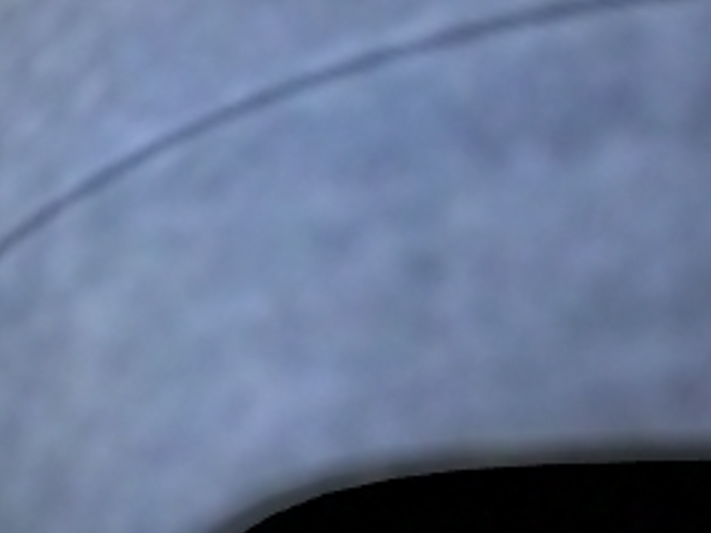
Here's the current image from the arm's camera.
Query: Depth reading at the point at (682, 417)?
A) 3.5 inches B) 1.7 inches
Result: A
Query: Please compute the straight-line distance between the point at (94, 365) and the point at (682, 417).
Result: 0.8 inches
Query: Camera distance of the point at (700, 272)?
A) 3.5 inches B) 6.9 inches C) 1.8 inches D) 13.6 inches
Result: A
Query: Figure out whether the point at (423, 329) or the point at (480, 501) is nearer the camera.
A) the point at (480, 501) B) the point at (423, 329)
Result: B
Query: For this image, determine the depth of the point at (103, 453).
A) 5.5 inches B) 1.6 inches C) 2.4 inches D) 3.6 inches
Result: D
